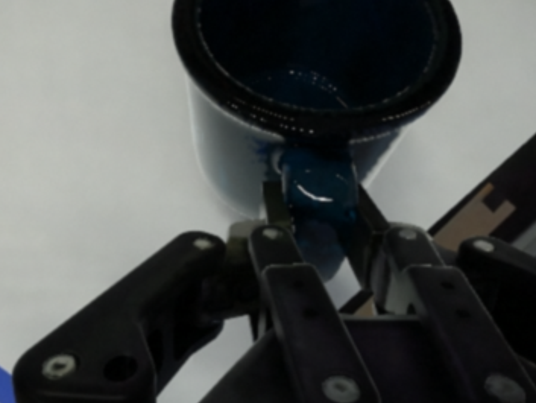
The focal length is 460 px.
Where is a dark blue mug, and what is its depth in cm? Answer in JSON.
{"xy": [310, 98], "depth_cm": 24.6}
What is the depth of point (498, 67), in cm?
28.5
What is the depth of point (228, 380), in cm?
8.0
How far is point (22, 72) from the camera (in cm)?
26.9
